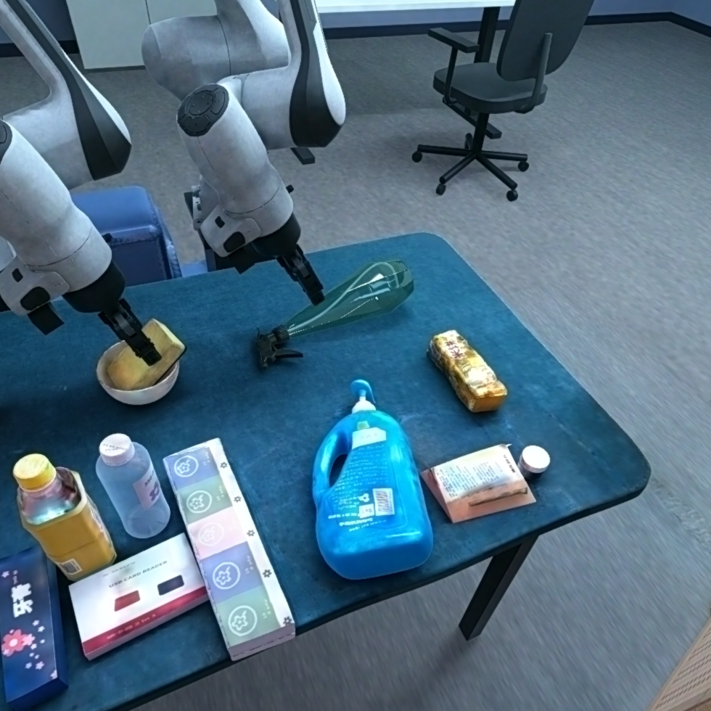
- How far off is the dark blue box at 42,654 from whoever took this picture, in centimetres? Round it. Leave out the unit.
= 58
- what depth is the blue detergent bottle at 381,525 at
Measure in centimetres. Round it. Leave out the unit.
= 65
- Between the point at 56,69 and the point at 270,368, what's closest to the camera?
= point at 56,69
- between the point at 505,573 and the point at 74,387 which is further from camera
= point at 505,573
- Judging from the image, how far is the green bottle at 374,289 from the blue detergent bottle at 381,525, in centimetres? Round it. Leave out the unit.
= 45
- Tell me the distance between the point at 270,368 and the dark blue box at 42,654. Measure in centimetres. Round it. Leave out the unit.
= 49
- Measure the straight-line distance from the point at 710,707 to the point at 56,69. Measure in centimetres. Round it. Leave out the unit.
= 128
